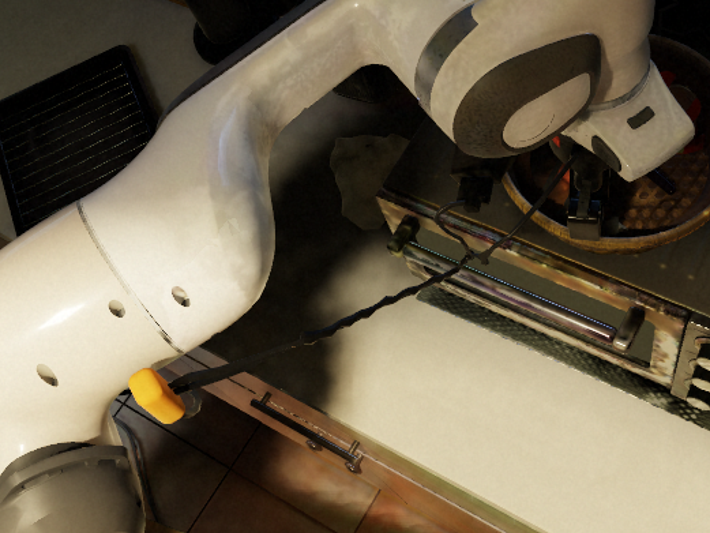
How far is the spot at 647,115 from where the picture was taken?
Approximately 22.9 in

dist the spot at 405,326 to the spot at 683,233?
Approximately 17.8 in

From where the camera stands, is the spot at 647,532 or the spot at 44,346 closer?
The spot at 44,346

